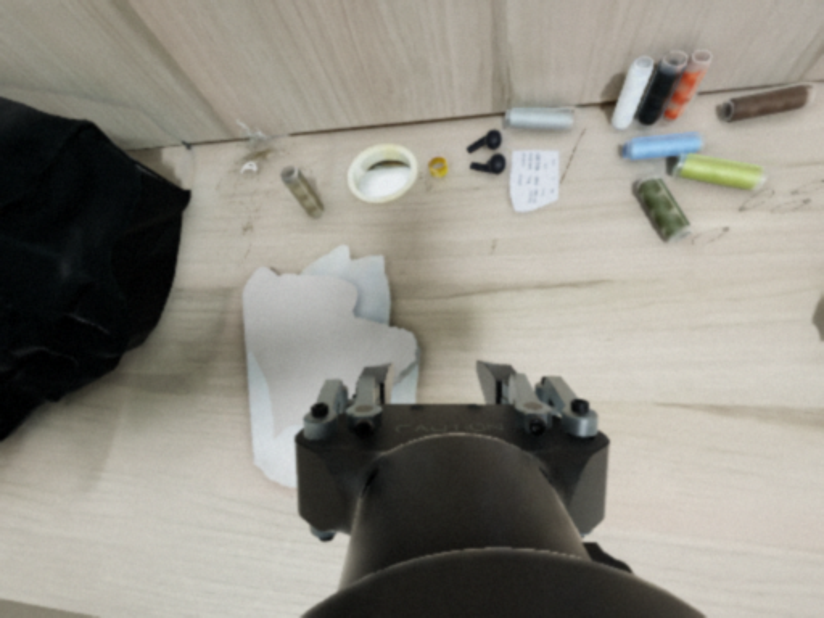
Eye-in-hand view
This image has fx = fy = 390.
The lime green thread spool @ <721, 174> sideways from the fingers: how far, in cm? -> right 23.1 cm
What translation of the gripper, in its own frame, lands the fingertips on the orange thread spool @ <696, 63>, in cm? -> right 20.5 cm, up 21.3 cm and forward 10.4 cm
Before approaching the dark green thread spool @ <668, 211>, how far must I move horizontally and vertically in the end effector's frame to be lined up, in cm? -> right 18.5 cm and up 9.9 cm
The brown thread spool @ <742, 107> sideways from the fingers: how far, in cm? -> right 26.0 cm
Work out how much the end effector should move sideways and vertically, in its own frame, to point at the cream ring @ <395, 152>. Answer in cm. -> left 3.5 cm and up 17.2 cm
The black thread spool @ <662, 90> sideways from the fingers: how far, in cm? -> right 19.0 cm
